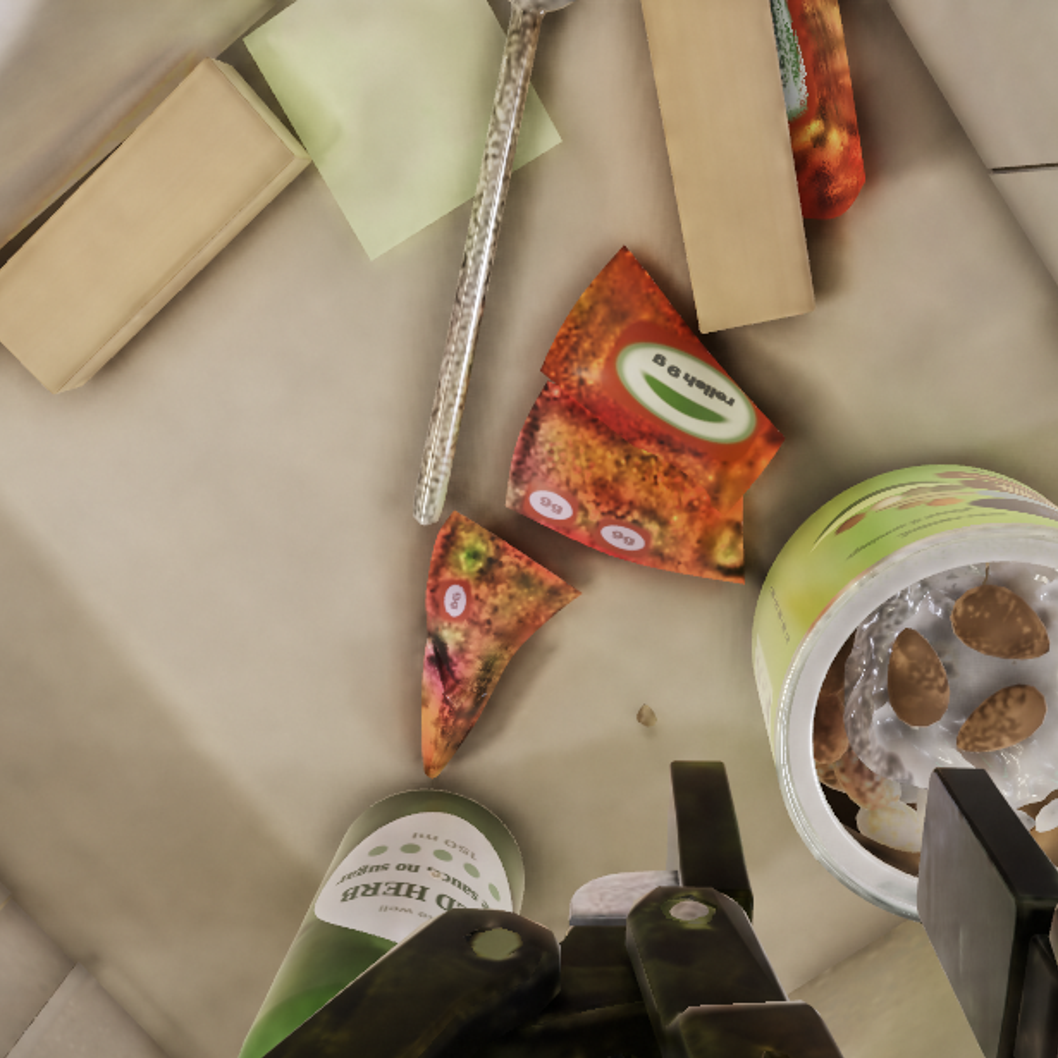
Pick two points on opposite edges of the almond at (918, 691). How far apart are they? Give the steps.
Actual size: about 2.1 cm
Endpoints: (918, 633), (918, 727)
Size in the image = 727 - 633 = 94 px
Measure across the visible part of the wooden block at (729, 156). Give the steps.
Actual size: about 2.5 cm
Endpoints: (671, 167), (791, 146)
Size in the image = sqrt((791 - 671)^2 + (167 - 146)^2) = 122 px
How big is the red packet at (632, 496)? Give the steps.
Actual size: about 5.8 cm
Endpoints: (518, 439), (742, 551)
Size in the image = sqrt((742 - 518)^2 + (551 - 439)^2) = 250 px
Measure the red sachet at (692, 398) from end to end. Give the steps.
Actual size: about 5.6 cm
Endpoints: (576, 303), (768, 461)
Size in the image = sqrt((768 - 576)^2 + (461 - 303)^2) = 249 px
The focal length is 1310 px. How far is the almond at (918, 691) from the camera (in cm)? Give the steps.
Distance from the camera = focal length * actual size / size in the image = 1310 * 2.1 / 94 = 29.3 cm
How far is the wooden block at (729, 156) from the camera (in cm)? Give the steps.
Distance from the camera = focal length * actual size / size in the image = 1310 * 2.5 / 122 = 26.8 cm
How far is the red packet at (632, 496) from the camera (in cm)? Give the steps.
Distance from the camera = focal length * actual size / size in the image = 1310 * 5.8 / 250 = 30.4 cm
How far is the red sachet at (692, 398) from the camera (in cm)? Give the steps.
Distance from the camera = focal length * actual size / size in the image = 1310 * 5.6 / 249 = 29.5 cm
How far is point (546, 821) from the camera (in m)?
0.338
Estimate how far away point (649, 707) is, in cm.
32.7
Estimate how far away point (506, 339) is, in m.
0.299
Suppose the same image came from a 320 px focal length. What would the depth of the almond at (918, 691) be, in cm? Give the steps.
Distance from the camera = focal length * actual size / size in the image = 320 * 2.1 / 94 = 7.1 cm
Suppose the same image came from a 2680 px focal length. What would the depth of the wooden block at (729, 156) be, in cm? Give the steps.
Distance from the camera = focal length * actual size / size in the image = 2680 * 2.5 / 122 = 54.9 cm
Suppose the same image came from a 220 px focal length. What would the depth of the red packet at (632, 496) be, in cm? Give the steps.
Distance from the camera = focal length * actual size / size in the image = 220 * 5.8 / 250 = 5.1 cm
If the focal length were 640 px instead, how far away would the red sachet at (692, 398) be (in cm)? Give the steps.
Distance from the camera = focal length * actual size / size in the image = 640 * 5.6 / 249 = 14.4 cm
